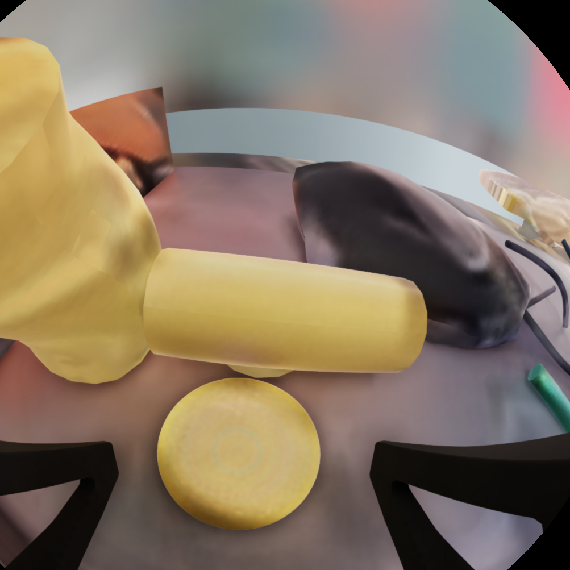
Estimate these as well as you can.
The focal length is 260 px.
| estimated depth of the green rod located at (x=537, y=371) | 9.9 cm |
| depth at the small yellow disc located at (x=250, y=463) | 6.9 cm |
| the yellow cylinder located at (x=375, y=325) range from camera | 7.7 cm |
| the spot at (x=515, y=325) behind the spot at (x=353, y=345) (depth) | 4.5 cm |
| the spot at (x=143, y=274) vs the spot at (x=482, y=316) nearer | the spot at (x=143, y=274) |
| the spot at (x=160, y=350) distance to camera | 7.3 cm |
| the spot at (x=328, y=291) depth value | 7.8 cm |
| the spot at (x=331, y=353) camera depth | 7.7 cm |
